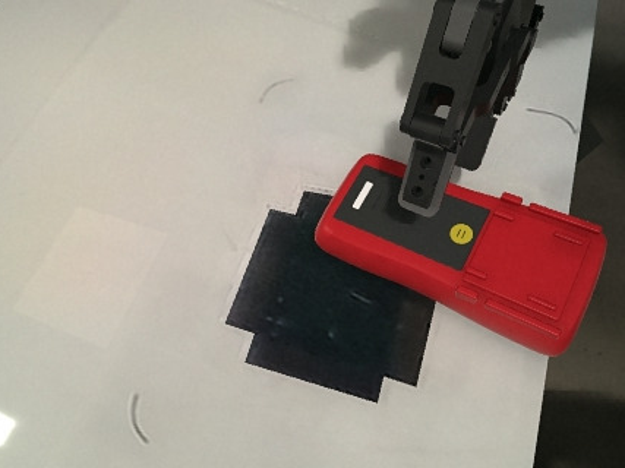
How far is the red multimeter @ (480, 249) from me, looking through this camera? Report lengths in inches. Round it. Reply in plain English.
12 in.
How far from the spot at pixel (603, 221) is the red multimeter @ (480, 249)? Report lengths in inches. Round it. Reply in plain English.
Around 39 in, point to point.
Checking: how far is the spot at pixel (536, 195) from my camera right now? Report lengths in inches. Round it. Reply in plain English.
I'd say 14 in.
What is the distance between the camera and the spot at pixel (73, 459)? Report lengths in inches. Round it. Reply in plain English.
Approximately 14 in.
Figure out whether the spot at pixel (191, 218) or the spot at pixel (145, 104) is nearer the camera. Reply in plain English.
The closer one is the spot at pixel (191, 218).
Taking 23 in as the threshold, is the spot at pixel (603, 221) beyond it from the camera?
yes
